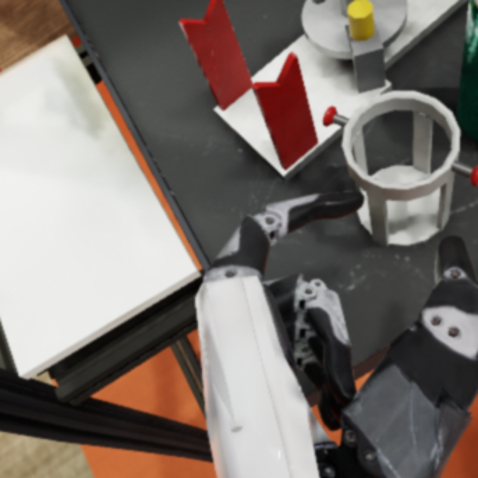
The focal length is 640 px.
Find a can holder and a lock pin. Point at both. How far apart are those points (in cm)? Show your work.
Can holder: at (392, 212), depth ≈ 43.1 cm
Lock pin: at (363, 28), depth ≈ 42.2 cm
Difference in the image plane ≈ 12.4 cm
Depth difference = 43.1 - 42.2 = 0.9 cm
Straight-line distance = √(difference in the image plane² + depth difference²) = √(12.4² + 0.9²) = 12.4 cm
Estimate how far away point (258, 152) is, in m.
0.470
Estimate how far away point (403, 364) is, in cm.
20.8
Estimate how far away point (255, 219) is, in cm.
25.8
